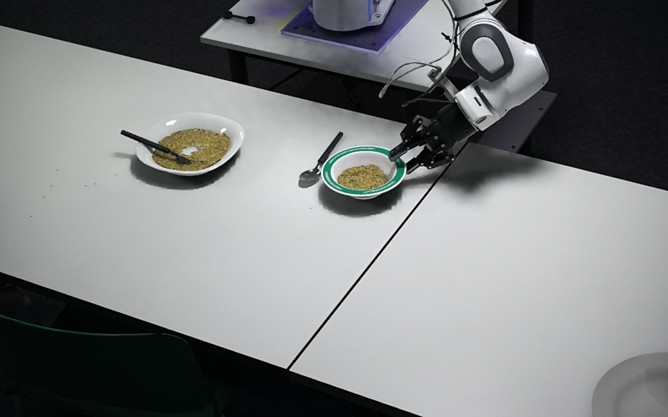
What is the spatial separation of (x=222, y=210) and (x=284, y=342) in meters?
0.414

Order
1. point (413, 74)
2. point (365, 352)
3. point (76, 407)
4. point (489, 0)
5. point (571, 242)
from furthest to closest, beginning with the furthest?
point (489, 0), point (413, 74), point (76, 407), point (571, 242), point (365, 352)

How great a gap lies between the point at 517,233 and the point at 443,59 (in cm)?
61.2

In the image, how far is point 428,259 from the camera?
2.586m

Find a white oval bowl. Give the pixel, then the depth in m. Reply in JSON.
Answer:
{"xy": [235, 128], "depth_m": 2.911}

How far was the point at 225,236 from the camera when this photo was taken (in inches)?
105.74

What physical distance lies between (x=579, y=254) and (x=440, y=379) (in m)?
0.409

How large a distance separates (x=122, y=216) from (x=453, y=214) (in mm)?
652

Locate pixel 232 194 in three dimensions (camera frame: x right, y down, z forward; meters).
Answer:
(-0.203, -0.028, 2.791)

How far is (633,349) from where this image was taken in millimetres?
2359

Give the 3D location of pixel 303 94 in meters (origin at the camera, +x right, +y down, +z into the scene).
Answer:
(-0.082, -0.304, 3.708)

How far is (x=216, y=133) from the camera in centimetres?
293.5

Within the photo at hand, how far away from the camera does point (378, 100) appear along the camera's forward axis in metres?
3.656

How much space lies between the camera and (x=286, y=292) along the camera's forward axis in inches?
100.06

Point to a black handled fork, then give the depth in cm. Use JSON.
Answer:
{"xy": [149, 143], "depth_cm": 288.1}

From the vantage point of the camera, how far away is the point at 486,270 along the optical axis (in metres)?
2.550

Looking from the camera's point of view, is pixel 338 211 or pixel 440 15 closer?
pixel 338 211

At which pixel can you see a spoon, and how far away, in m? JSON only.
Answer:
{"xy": [309, 174], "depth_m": 2.822}

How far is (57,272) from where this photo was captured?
103.71 inches

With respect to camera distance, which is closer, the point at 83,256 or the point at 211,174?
the point at 83,256
